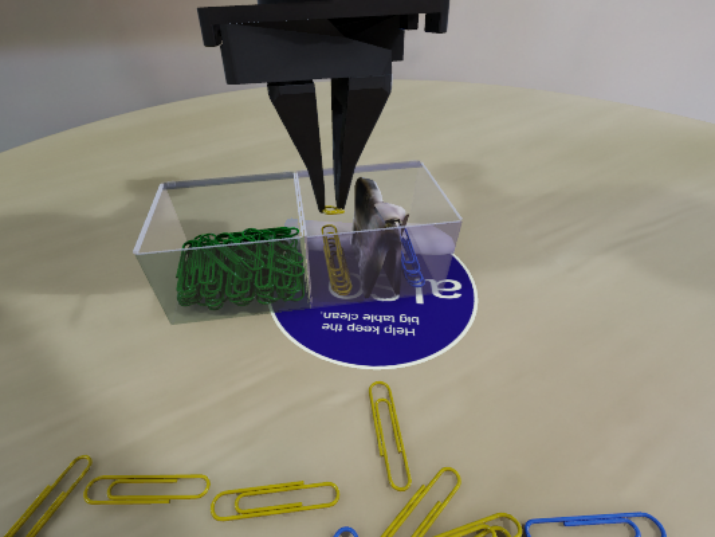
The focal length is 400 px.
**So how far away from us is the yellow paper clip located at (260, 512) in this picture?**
150 mm

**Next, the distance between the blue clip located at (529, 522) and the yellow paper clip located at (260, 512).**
100 mm

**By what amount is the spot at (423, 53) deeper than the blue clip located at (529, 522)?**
466 mm

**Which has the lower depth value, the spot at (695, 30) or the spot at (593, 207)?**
The spot at (593, 207)

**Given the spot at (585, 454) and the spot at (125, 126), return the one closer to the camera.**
The spot at (585, 454)

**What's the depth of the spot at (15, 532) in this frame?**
141 mm

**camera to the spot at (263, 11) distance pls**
152 mm

